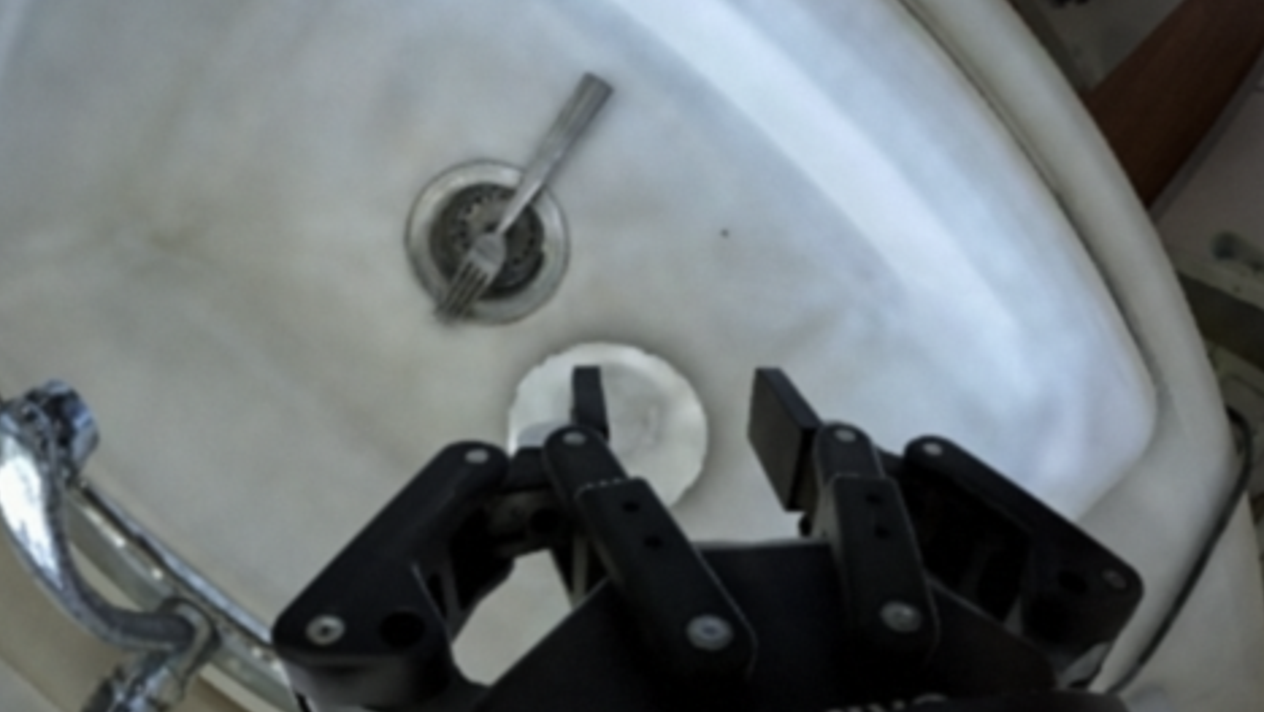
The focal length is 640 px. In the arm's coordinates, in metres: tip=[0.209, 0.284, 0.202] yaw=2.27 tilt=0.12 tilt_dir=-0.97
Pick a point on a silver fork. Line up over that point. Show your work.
Silver fork: at (569, 131)
Where the gripper would land: (656, 232)
Gap right in the image: about -0.058 m
Gap up in the image: about 0.067 m
Image right, in the arm's axes = (cos(yaw), sin(yaw)) = (cos(2.27), sin(2.27)) = (-0.644, 0.765)
Image up, in the arm's axes = (-sin(yaw), cos(yaw)) = (-0.765, -0.644)
Move = gap right * image right + gap up * image up = -0.058 * (-0.644, 0.765) + 0.067 * (-0.765, -0.644) = (-0.014, -0.088) m
Goal = tip + move = (0.209, 0.284) + (-0.014, -0.088) = (0.195, 0.196) m
Length of the move = sqrt((-0.014)^2 + (-0.088)^2) = 0.089 m
Lined up already (within 0.02 m)? 0.089 >= 0.02, so no
